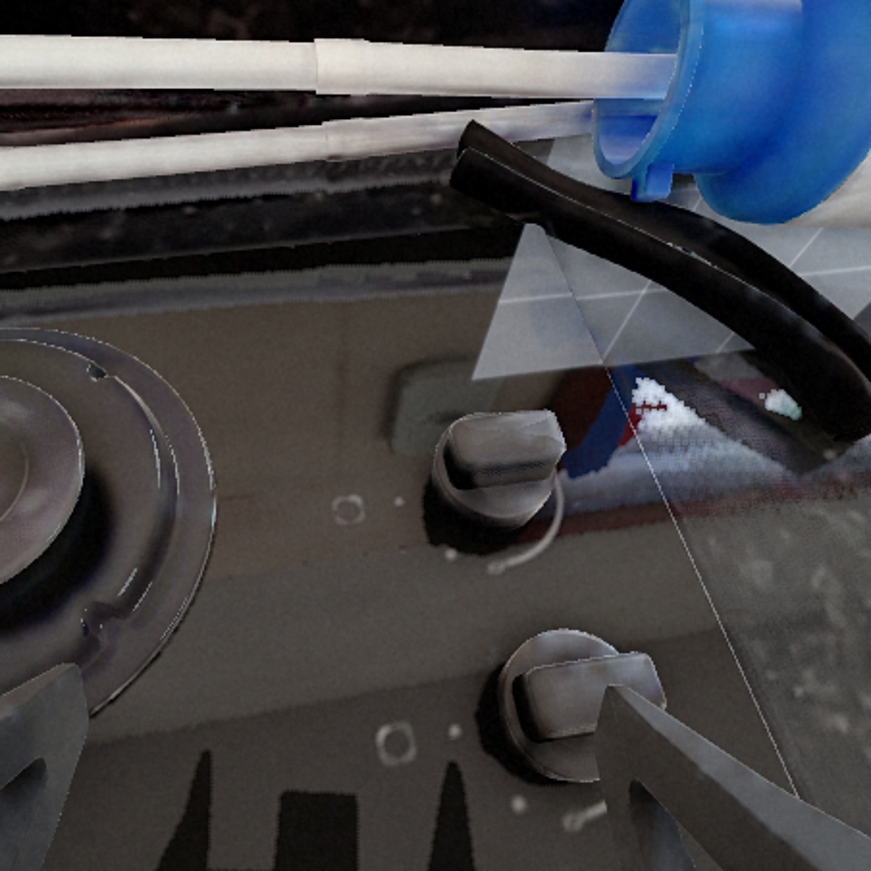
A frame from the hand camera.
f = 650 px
| object width the gas knob at (x=496, y=463) | 37 millimetres |
